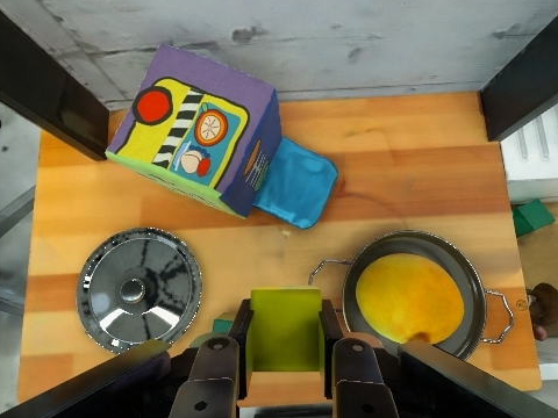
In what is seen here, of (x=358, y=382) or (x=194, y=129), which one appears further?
(x=194, y=129)

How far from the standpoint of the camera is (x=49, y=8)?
0.170 m

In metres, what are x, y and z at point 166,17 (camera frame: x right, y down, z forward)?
(-0.065, -0.112, 0.178)

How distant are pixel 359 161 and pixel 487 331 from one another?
167 mm

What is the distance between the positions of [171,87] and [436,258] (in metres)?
0.223

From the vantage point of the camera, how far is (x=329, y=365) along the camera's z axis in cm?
9.2

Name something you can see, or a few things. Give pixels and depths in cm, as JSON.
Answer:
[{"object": "metal lid", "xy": [120, 274], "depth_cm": 23.2}, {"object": "colourful activity cube", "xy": [235, 150], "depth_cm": 16.6}, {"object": "green block", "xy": [521, 216], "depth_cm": 30.8}, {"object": "yellow round toy", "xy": [399, 295], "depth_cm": 17.1}]

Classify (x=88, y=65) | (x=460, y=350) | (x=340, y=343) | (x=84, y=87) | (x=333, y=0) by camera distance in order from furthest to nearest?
1. (x=84, y=87)
2. (x=88, y=65)
3. (x=460, y=350)
4. (x=333, y=0)
5. (x=340, y=343)

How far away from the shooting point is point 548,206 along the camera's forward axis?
13.32 inches

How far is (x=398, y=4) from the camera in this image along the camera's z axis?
6.76 inches

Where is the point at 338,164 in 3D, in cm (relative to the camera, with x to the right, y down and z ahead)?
(5.2, -3.7, 24.7)

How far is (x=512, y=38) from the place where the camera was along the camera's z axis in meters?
0.198

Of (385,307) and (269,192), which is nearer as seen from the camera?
(385,307)

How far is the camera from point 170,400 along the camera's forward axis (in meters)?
0.077

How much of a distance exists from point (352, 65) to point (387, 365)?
0.207m

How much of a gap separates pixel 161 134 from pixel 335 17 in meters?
0.126

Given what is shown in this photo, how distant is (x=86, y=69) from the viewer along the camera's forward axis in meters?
0.215

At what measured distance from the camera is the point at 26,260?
32.59 inches
